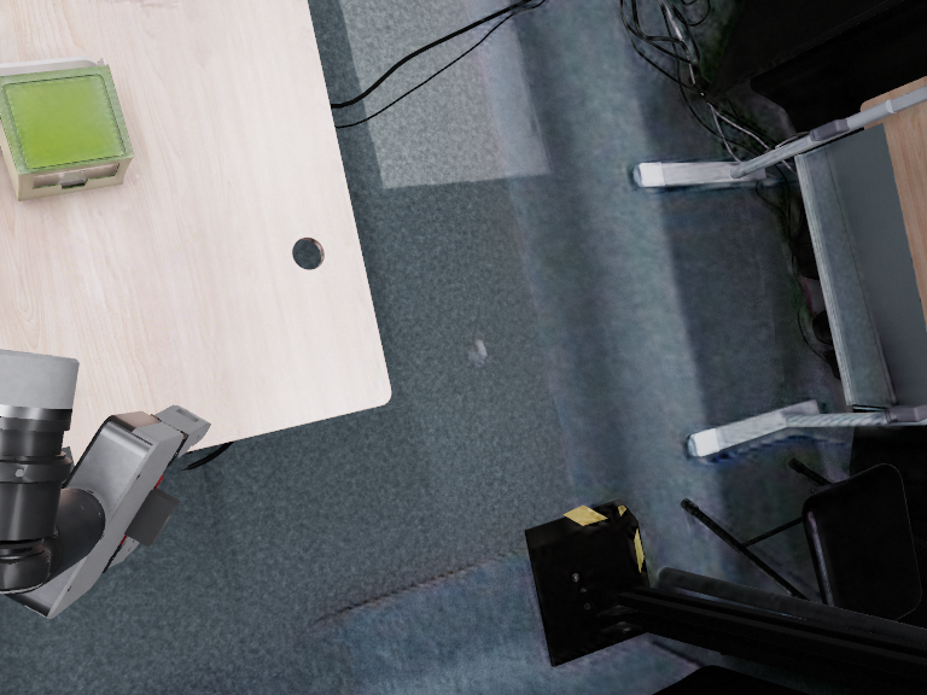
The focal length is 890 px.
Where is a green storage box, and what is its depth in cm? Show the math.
Location: (56, 114)
Endpoints: (54, 70), (74, 192)
Size in pixels = sqrt((74 - 54)**2 + (192 - 70)**2) = 124 px
Physical size ~ 16.5 cm
Distance = focal length * physical size / size in pixels = 890 * 16.5 / 124 = 118.4 cm
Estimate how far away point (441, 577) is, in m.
2.060
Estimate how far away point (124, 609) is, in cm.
175.2
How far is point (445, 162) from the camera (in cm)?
218.5
